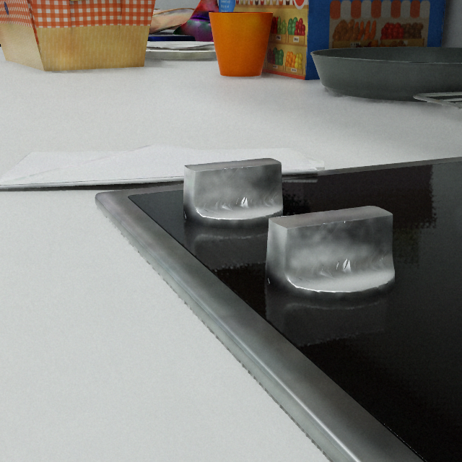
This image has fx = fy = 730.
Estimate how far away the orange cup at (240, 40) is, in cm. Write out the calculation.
Real span ≈ 7.7 cm
Edges: (240, 12), (240, 76)
Apparent span = 76 - 12 = 64 px
Distance from the camera = focal length · real span / apparent span = 730 · 7.7 / 64 = 87.8 cm
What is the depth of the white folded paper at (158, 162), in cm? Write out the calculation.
Real span ≈ 16.7 cm
Edges: (8, 170), (305, 155)
Apparent span = √((305 - 8)² + (170 - 155)²) = 297 px
Distance from the camera = focal length · real span / apparent span = 730 · 16.7 / 297 = 41.0 cm
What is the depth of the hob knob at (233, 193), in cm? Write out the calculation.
Real span ≈ 4.1 cm
Edges: (183, 195), (282, 192)
Apparent span = √((282 - 183)² + (195 - 192)²) = 99 px
Distance from the camera = focal length · real span / apparent span = 730 · 4.1 / 99 = 30.2 cm
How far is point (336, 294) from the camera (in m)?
0.214
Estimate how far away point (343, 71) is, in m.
0.701
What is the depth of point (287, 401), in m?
0.165
